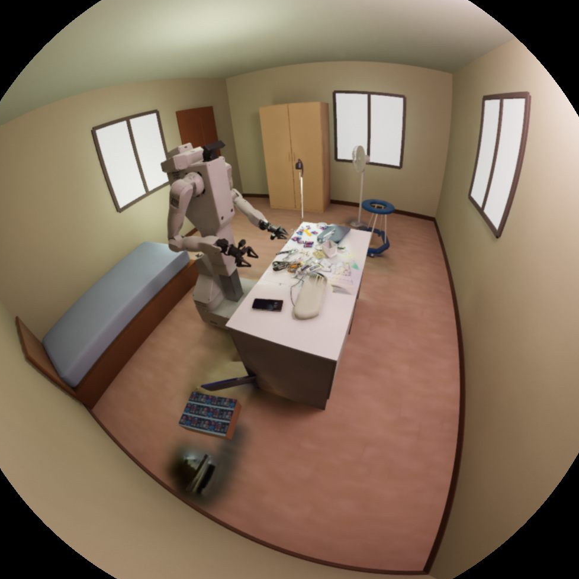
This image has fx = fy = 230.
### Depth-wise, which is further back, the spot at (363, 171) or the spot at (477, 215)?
I'd go with the spot at (363, 171).

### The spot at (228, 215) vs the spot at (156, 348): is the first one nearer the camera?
Yes.

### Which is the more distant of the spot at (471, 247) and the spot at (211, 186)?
I'd go with the spot at (471, 247).

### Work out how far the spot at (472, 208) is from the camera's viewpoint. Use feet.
I'd estimate 6 ft.

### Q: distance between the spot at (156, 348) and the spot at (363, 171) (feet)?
approx 11 ft

